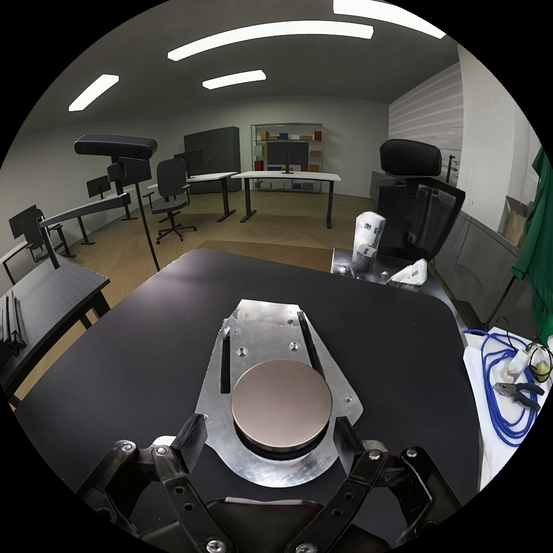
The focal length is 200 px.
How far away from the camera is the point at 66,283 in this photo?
1.289 ft

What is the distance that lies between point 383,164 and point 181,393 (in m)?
1.108

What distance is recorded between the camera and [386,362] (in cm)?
25.1

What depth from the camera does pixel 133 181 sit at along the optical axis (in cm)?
86.9

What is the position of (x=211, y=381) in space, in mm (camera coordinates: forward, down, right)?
(214, 126, -77)

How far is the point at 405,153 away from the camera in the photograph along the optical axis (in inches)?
26.72

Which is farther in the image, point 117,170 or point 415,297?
point 415,297

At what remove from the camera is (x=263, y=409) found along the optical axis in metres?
0.089

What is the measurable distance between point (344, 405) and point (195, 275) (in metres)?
0.400

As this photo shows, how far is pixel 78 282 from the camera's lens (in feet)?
1.306

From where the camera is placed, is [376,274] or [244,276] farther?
[376,274]

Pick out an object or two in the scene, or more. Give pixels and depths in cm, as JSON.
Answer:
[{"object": "blue cable", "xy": [493, 337], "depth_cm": 26.5}]

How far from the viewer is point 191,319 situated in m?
0.331

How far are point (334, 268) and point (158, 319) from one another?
19.50 inches

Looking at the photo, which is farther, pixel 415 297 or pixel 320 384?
pixel 415 297

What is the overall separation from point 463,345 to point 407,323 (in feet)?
0.419

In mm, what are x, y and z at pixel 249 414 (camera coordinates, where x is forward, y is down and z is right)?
(86, 70, -14)

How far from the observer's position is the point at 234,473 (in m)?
0.138
